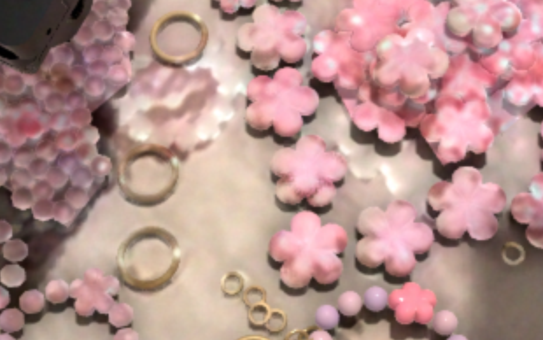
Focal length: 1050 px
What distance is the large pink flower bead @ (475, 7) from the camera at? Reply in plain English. About 0.380 m.
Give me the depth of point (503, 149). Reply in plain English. About 0.384 m.
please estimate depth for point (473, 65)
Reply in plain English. The depth is 0.384 m.
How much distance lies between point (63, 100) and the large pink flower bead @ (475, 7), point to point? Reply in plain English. roughly 0.157 m
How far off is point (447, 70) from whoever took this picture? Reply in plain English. Somewhere near 0.384 m.
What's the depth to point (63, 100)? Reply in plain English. Depth: 0.400 m.
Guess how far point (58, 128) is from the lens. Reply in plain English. Its depth is about 0.396 m.
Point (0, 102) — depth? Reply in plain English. Somewhere near 0.400 m.
